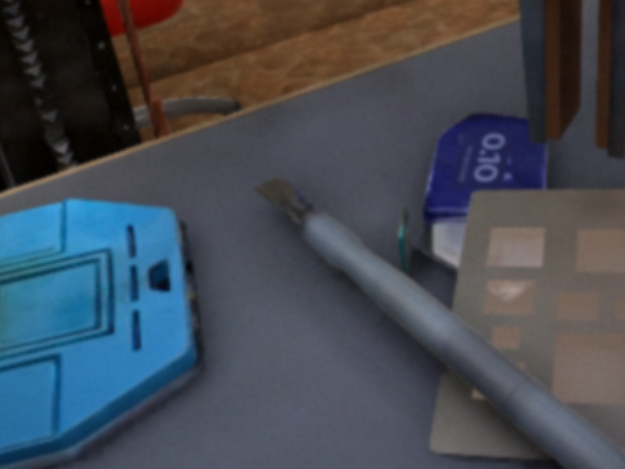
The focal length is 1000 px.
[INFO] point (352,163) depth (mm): 291
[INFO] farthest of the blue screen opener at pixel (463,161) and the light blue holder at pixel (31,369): blue screen opener
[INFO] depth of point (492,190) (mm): 261
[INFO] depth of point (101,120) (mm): 902
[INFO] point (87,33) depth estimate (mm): 825
